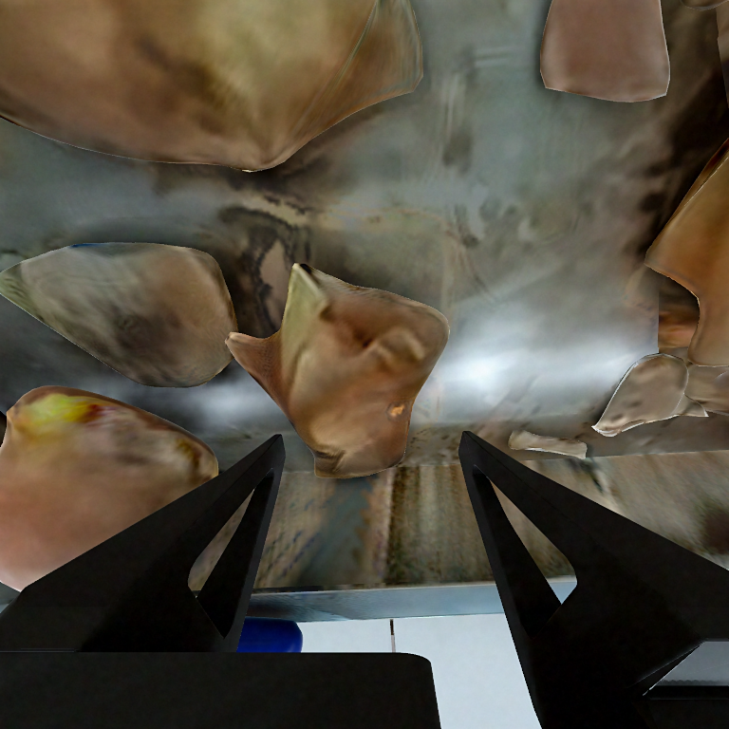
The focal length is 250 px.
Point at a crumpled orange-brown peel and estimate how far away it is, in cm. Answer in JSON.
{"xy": [335, 369], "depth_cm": 9.0}
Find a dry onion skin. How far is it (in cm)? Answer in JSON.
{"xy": [637, 396], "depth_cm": 13.3}
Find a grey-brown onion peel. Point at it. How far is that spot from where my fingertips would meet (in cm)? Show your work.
Where the fingertips would meet: pixel (371, 445), depth: about 11.6 cm
Grey-brown onion peel: pixel (183, 304), depth: about 9.9 cm
Ahead = object depth - fingertip depth = 9.9 - 11.6 = -1.7 cm
Right of the fingertips: about -7.5 cm
Down from the fingertips: about -6.1 cm
Distance = sqrt(ahead^2 + right^2 + down^2) = sqrt((-1.7)^2 + (-7.5)^2 + (-6.1)^2) = 9.8 cm
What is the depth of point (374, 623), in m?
1.408
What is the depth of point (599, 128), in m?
0.083
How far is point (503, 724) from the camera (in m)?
1.099
